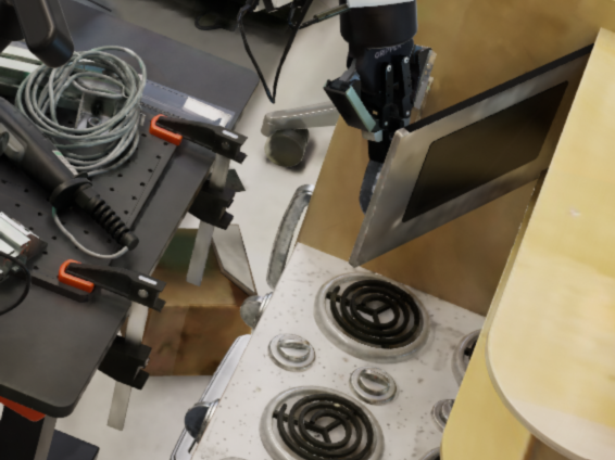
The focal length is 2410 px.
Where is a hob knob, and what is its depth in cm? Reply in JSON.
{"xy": [372, 383], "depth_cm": 259.8}
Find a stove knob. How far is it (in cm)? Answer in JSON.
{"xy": [296, 350], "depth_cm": 260.4}
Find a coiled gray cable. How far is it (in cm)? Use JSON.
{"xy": [121, 71], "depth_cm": 256.3}
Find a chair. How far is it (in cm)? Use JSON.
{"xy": [275, 126], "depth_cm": 370.7}
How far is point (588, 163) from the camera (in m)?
2.299
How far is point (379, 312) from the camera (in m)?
2.692
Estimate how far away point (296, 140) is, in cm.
370.6
